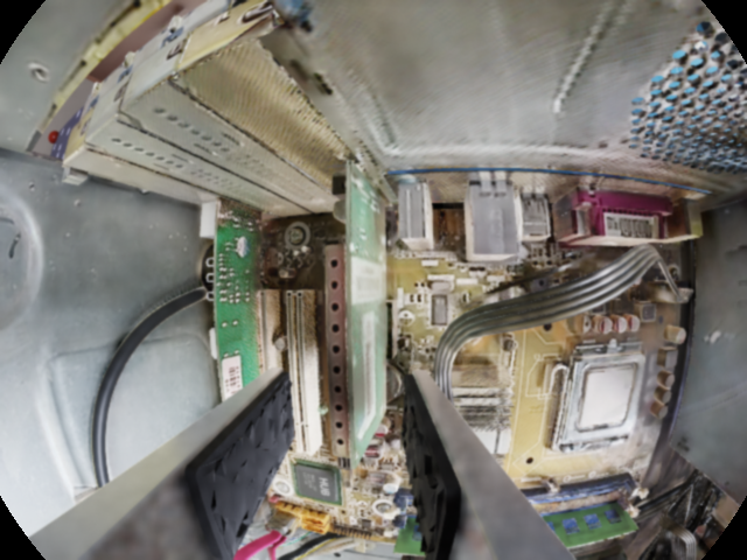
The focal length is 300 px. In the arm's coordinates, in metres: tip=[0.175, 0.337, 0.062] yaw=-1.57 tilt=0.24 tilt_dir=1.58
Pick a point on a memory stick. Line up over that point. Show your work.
Memory stick: pixel (572, 525)
Where the gripper would land: (358, 394)
Gap right in the picture ≈ 0.106 m
Gap up in the picture ≈ -0.092 m
Picture right, in the arm's axes = (cos(yaw), sin(yaw)) = (cos(-1.57), sin(-1.57)) = (0.001, -1.000)
Picture up, in the arm's axes = (-sin(yaw), cos(yaw)) = (1.000, 0.001)
Move = gap right × picture right + gap up × picture up = 0.106 × (0.001, -1.000) + (-0.092) × (1.000, 0.001) = (-0.092, -0.106) m
New position = tip + move = (0.175, 0.337) + (-0.092, -0.106) = (0.083, 0.231) m
Length of the move = √((-0.092)² + (-0.106)²) = 0.140 m
Lined up to begin with (within 0.02 m)? 0.140 ≥ 0.02, so no
